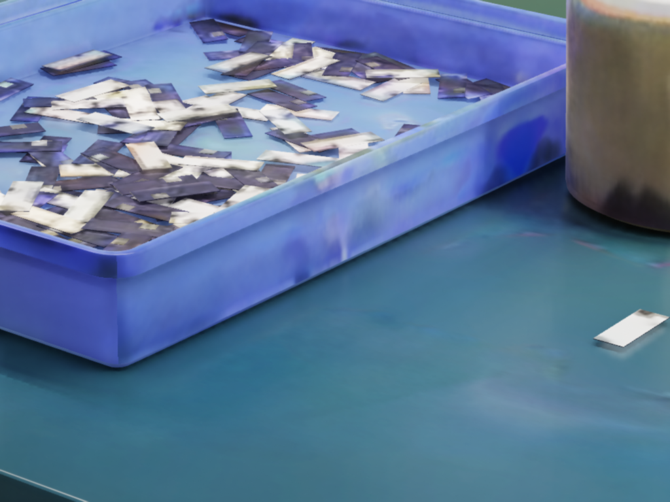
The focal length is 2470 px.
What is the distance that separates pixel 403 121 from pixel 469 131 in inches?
3.35

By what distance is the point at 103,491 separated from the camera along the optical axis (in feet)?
2.490

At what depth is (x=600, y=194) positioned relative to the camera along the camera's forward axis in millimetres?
976

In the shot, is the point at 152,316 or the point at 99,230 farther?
the point at 99,230

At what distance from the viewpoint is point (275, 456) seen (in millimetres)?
783

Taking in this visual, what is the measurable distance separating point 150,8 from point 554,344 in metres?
0.379

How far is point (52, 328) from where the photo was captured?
853 millimetres

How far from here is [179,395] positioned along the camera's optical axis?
824mm

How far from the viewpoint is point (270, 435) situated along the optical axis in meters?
0.797

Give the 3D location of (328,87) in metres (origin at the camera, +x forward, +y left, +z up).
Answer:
(1.106, 0.003, 0.073)

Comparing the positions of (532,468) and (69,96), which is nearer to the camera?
(532,468)

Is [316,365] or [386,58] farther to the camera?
[386,58]

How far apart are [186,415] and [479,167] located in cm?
23.1

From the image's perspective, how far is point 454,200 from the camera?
0.986 m

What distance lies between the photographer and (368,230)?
0.941 metres

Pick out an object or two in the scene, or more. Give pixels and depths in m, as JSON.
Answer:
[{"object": "flat rectangular strip", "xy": [311, 163], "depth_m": 1.003}, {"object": "dark flat rectangle", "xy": [50, 180], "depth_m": 0.984}]

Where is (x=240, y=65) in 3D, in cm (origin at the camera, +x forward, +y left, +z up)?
(112.3, 4.3, 8.5)
